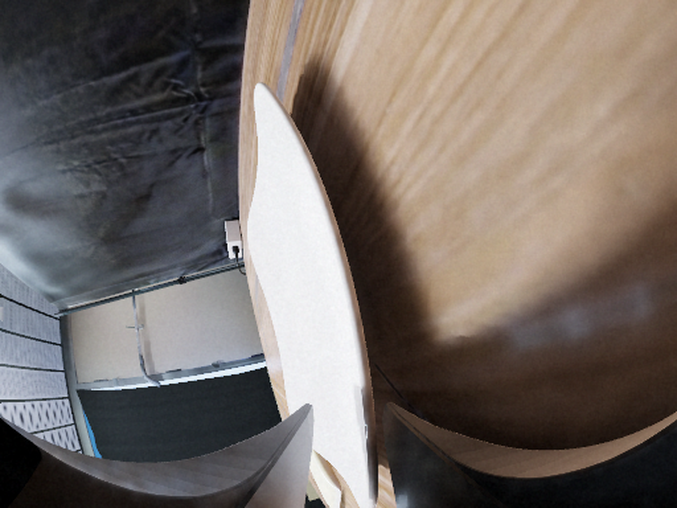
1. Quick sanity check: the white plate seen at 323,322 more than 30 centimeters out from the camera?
No
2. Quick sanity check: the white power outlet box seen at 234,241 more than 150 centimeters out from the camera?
No
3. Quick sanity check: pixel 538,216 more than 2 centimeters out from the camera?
Yes
